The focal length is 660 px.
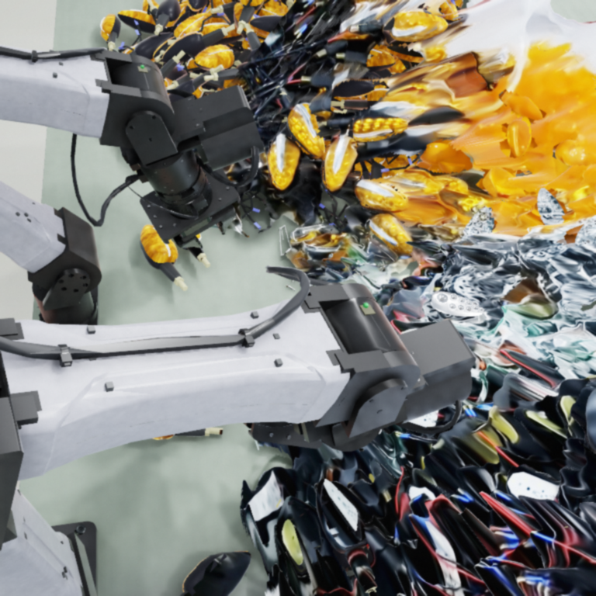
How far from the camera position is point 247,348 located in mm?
352

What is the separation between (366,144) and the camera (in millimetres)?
960

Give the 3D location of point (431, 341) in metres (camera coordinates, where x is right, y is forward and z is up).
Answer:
(0.097, 0.475, -0.032)

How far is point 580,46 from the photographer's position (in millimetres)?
1176

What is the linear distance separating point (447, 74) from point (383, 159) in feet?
0.590

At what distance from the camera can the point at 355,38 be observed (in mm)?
963

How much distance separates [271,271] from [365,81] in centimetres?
59.5

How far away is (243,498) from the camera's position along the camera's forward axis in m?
0.696

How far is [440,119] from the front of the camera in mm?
1003

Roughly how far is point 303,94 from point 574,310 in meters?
0.498

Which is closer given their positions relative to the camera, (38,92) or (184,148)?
(38,92)

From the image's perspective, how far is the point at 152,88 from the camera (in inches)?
23.38

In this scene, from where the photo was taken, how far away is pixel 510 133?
1.074m

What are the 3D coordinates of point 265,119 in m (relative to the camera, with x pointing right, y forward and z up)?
(-0.049, 0.982, 0.267)

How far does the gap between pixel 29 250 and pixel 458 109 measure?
2.224ft

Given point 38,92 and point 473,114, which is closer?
point 38,92

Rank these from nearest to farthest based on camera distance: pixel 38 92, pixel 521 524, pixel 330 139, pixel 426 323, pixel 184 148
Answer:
1. pixel 38 92
2. pixel 521 524
3. pixel 184 148
4. pixel 426 323
5. pixel 330 139

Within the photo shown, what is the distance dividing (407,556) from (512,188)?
61.0 centimetres

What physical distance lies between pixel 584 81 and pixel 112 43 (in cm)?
83.4

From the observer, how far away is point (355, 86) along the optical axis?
0.970 metres

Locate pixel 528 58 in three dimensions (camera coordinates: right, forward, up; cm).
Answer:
(39.4, 112.8, 41.0)

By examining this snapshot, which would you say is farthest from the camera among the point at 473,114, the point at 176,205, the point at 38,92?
the point at 473,114

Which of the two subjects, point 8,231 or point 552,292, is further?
point 552,292
